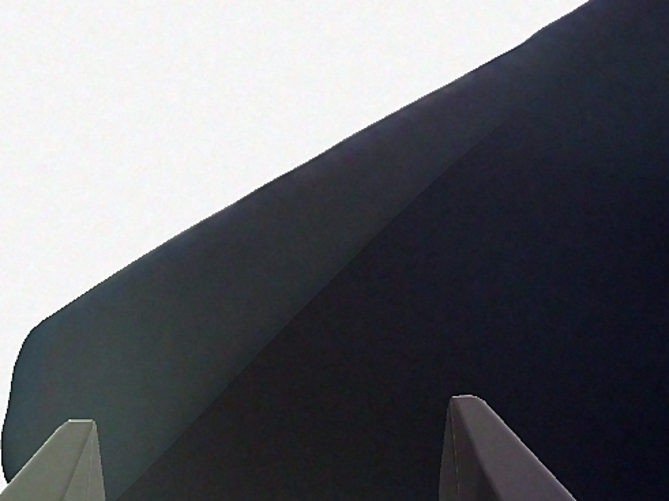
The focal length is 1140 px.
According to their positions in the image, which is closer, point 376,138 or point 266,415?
point 266,415

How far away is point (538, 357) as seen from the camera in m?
0.217

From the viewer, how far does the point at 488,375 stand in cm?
21.6

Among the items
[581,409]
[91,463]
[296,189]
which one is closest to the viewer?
[91,463]

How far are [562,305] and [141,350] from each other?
3.29 inches

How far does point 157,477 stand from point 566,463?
0.246 ft

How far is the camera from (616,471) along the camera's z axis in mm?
208

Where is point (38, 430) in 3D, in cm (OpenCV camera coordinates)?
(-5.7, 3.5, 21.8)

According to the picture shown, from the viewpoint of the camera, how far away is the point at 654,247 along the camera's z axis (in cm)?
22.6

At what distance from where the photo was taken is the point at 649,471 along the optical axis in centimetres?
20.7

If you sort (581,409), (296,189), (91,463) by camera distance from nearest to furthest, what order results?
(91,463) < (581,409) < (296,189)

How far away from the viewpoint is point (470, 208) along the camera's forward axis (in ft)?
0.771

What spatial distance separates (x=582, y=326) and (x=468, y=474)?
0.122 meters

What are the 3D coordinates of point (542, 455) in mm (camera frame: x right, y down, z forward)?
(38, 38, 209)

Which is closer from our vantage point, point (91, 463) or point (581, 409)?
point (91, 463)

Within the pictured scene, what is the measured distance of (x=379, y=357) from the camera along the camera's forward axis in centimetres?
22.0

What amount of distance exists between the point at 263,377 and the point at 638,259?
77 mm

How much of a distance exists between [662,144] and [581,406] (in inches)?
2.52

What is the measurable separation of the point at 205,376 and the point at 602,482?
78 mm

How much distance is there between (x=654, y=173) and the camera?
237 mm

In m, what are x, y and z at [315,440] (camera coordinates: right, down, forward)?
(-0.004, 0.035, 0.212)

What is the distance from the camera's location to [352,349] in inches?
8.69
